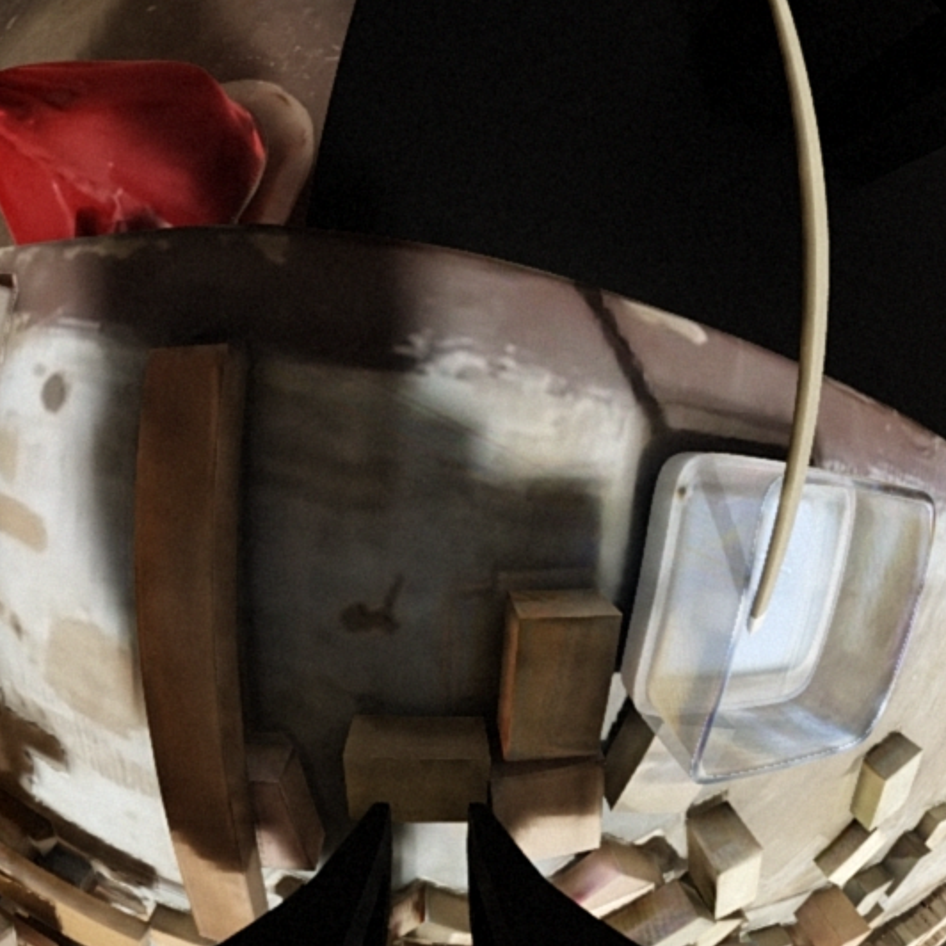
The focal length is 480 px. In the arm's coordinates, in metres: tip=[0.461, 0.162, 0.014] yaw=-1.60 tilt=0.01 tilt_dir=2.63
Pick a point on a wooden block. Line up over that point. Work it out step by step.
Wooden block: at (425, 754)
Where the gripper would land: (429, 804)
Offset right in the picture ~ 0.000 m
Offset up in the picture ~ 0.014 m
Picture right, in the arm's axes = (cos(yaw), sin(yaw)) = (cos(-1.60), sin(-1.60)) = (-0.029, -1.000)
Picture up, in the arm's axes = (-sin(yaw), cos(yaw)) = (1.000, -0.029)
Move = offset right * picture right + offset up * picture up = 0.000 * (-0.029, -1.000) + 0.014 * (1.000, -0.029) = (0.014, 0.000) m
New position = tip + move = (0.461, 0.162) + (0.014, 0.000) = (0.475, 0.162) m
Length of the move = sqrt(0.014**2 + 0.000**2) = 0.014 m
Lined up to begin with (within 0.02 m)? 0.014 < 0.02, so yes
